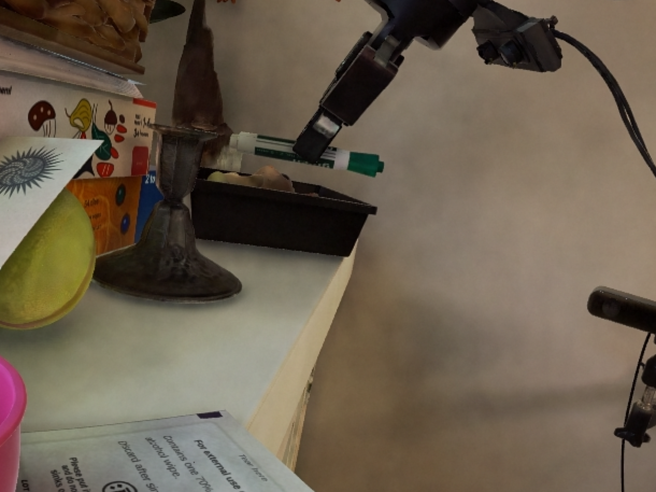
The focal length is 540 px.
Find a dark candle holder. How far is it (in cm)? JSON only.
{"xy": [158, 263], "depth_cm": 28.6}
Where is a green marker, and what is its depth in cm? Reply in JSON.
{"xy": [275, 143], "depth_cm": 41.0}
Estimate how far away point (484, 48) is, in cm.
40.1
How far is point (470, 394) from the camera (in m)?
0.74
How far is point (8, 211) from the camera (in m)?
0.16
